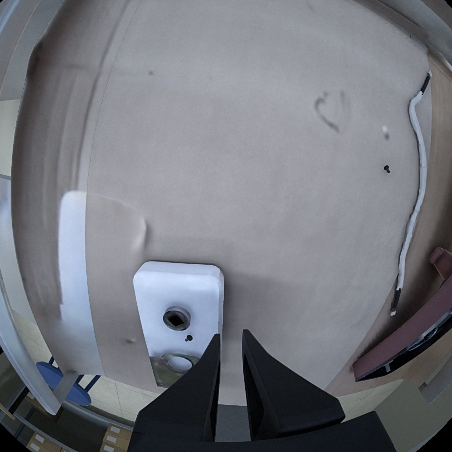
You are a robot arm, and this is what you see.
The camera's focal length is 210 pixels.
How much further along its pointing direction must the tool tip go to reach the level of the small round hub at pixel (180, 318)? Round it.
3 centimetres.
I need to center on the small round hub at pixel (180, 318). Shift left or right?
Left.
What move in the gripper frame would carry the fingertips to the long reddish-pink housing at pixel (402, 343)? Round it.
18 centimetres right, then 7 centimetres down, then 1 centimetre forward.
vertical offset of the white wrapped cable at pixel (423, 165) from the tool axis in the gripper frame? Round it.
The gripper's vertical error to the white wrapped cable at pixel (423, 165), expressed in its own frame, is 11 centimetres up.
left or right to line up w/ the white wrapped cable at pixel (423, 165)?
Right.
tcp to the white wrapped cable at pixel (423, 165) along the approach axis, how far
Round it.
5 centimetres.
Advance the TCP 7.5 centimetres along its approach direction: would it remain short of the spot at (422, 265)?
Nope.
